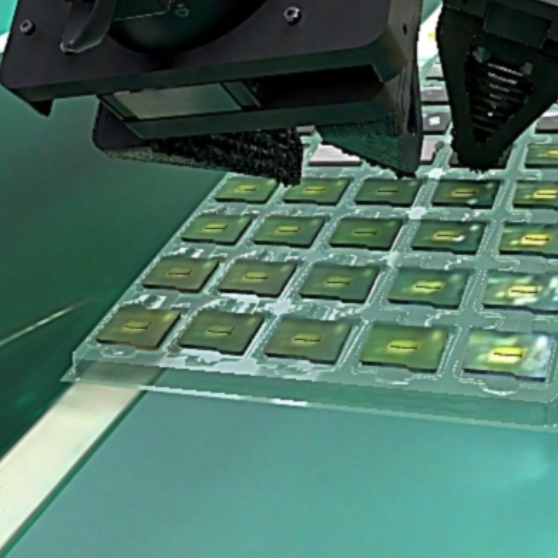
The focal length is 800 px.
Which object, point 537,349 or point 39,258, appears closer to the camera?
point 537,349

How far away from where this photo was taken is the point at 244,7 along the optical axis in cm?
17.7

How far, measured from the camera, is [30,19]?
21.2cm

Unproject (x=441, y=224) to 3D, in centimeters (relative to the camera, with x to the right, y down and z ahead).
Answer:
(7.6, -2.5, 36.9)

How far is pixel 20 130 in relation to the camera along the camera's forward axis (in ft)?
2.02

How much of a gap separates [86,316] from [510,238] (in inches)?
7.89

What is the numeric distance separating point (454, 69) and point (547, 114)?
10.0 cm

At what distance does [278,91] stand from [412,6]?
0.04 m

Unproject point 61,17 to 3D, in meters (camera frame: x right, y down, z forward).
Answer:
(-0.051, -0.062, 0.207)

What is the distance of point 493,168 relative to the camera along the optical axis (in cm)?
40.7

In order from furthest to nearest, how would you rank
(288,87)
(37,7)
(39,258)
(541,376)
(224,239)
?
(39,258)
(224,239)
(541,376)
(37,7)
(288,87)

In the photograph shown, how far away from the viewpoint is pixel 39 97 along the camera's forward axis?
208 mm

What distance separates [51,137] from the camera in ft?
1.95

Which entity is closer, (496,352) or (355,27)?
(355,27)

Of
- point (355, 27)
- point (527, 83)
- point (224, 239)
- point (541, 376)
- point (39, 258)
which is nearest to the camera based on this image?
point (355, 27)

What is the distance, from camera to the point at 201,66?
0.18 m

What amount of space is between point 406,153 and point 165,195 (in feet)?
0.87

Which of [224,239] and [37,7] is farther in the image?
[224,239]

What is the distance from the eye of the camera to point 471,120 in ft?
1.28

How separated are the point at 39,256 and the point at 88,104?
0.726 feet

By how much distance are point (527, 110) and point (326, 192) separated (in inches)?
4.25

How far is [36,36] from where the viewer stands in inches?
8.22

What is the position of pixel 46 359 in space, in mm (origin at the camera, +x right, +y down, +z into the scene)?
(-102, 36, 367)
